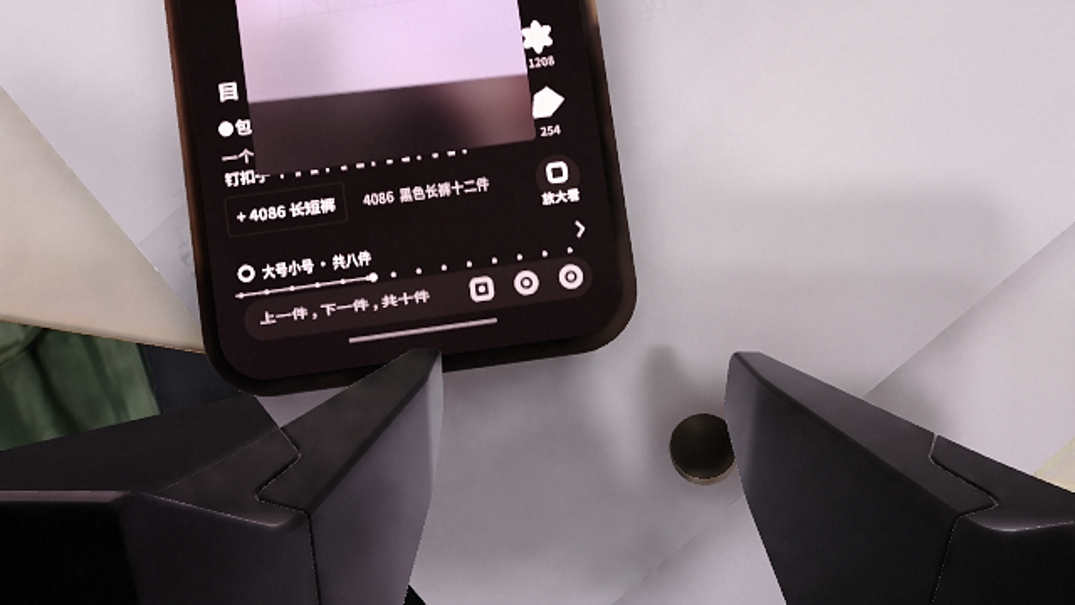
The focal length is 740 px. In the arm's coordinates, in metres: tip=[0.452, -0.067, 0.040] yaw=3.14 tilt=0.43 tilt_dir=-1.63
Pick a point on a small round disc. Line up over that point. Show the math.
Small round disc: at (713, 459)
Spot straight below the gripper: (566, 371)
Error right in the picture ≈ 0.029 m
Error up in the picture ≈ -0.017 m
Picture right, in the arm's axes = (cos(yaw), sin(yaw)) = (cos(3.14), sin(3.14)) = (-1.000, 0.002)
Picture up, in the arm's axes = (-sin(yaw), cos(yaw)) = (-0.002, -1.000)
Move = error right × picture right + error up × picture up = 0.029 × (-1.000, 0.002) + (-0.017) × (-0.002, -1.000) = (-0.029, 0.017) m
Goal = tip + move = (0.452, -0.067) + (-0.029, 0.017) = (0.423, -0.050) m
Length of the move = √((-0.029)² + 0.017²) = 0.034 m
Lined up to begin with (within 0.02 m)? 0.034 ≥ 0.02, so no
